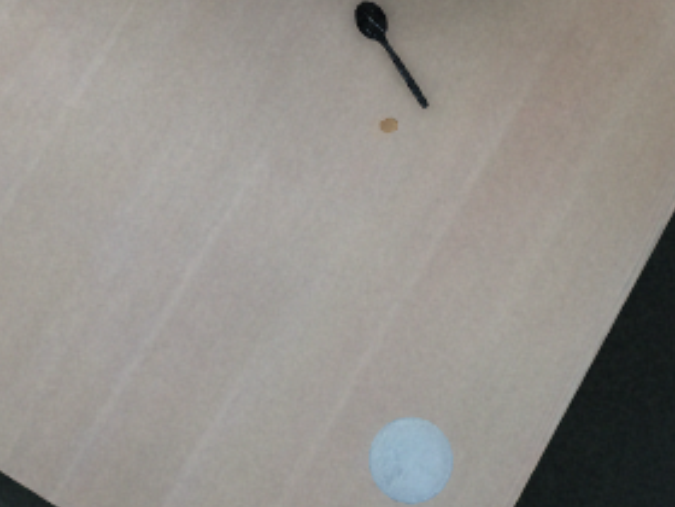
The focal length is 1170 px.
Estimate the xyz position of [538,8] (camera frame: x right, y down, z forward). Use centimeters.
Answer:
(19.5, -23.8, 113.1)

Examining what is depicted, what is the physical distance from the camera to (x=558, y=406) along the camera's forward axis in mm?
1073

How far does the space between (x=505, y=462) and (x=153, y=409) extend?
32.2 centimetres

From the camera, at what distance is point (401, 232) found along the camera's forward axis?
3.595 ft

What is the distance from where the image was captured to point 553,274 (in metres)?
1.091

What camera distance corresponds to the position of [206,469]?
106.1cm

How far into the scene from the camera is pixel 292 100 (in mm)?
1115

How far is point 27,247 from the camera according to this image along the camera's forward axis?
1090 mm

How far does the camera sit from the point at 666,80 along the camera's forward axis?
44.13 inches

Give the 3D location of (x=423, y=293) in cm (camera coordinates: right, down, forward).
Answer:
(7.9, 3.6, 108.7)

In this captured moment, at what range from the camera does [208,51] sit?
44.14 inches

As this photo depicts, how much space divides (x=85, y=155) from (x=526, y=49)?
0.435 metres

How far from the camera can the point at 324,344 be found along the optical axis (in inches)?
42.50

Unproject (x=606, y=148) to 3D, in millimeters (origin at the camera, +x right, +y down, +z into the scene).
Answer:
(254, -100, 1110)
